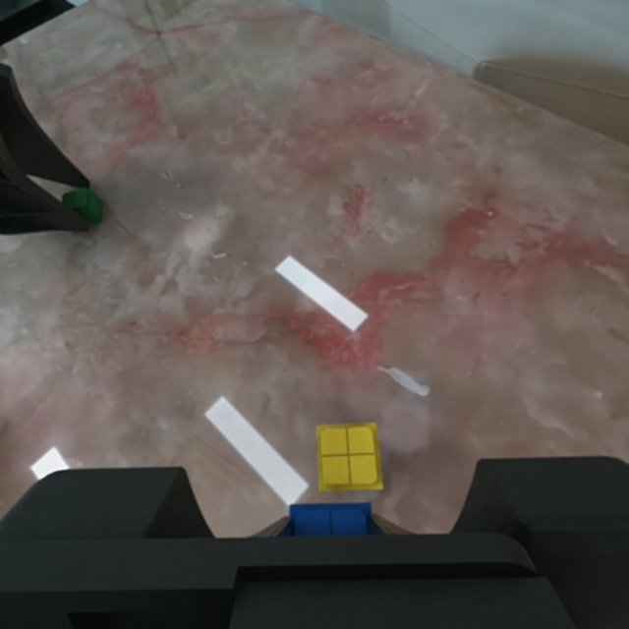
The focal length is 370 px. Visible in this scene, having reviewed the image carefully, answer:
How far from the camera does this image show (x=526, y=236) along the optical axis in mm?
350

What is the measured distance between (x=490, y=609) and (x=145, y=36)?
0.74m

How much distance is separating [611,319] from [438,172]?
0.21m

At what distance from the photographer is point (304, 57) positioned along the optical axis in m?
0.50

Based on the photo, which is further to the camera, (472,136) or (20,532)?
(472,136)

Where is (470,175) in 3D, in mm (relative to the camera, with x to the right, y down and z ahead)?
(164, -147, 388)

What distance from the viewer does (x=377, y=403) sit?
0.961 ft

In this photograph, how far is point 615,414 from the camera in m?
0.28

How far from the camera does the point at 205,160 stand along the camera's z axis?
0.43 meters

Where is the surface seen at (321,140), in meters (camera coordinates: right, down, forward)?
(0.009, -0.204, 0.429)

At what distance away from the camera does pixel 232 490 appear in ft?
0.90

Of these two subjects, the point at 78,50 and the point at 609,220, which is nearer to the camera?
the point at 609,220

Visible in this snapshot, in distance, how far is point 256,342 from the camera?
32.4 centimetres

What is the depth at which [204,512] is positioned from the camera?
269 mm

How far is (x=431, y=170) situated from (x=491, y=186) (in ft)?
0.21

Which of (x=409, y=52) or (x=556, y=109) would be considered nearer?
(x=556, y=109)

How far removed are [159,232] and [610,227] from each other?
1.459 feet

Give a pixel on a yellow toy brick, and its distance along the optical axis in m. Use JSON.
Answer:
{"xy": [344, 461], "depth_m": 0.183}
